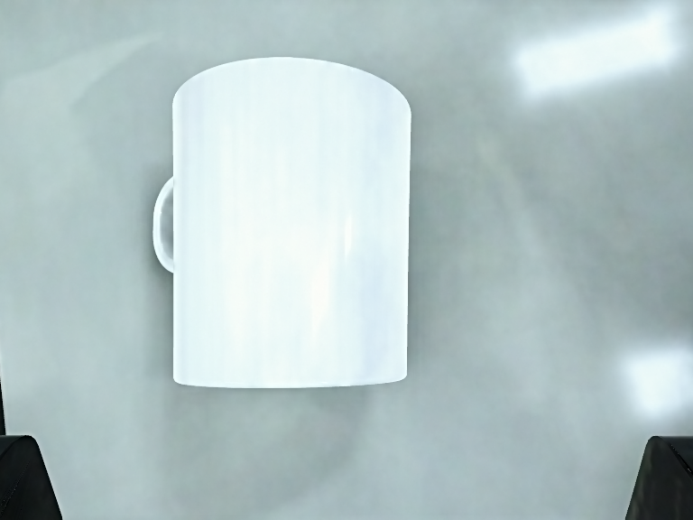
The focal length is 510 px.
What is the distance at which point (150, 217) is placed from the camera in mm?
198

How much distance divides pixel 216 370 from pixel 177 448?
3.02 inches

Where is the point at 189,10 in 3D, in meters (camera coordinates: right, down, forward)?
(-0.066, -0.105, 0.216)

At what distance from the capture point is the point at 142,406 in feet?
0.60

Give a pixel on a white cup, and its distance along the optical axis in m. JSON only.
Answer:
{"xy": [256, 217], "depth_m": 0.122}

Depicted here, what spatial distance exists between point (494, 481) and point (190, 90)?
15.2 cm

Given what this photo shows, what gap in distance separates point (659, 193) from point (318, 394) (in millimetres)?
142

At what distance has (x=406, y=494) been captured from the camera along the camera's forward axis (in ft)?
0.56

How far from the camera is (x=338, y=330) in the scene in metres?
0.12

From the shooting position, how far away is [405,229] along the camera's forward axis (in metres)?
0.14

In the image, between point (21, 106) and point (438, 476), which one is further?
point (21, 106)

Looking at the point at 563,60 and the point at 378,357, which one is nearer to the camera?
the point at 378,357

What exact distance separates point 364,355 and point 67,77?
0.591 ft

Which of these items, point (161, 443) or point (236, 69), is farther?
point (161, 443)

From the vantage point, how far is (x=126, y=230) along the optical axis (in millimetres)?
198

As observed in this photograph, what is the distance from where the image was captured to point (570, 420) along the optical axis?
17.1 centimetres

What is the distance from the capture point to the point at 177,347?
0.437ft

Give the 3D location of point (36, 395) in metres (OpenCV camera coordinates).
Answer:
(-0.113, 0.049, 0.188)
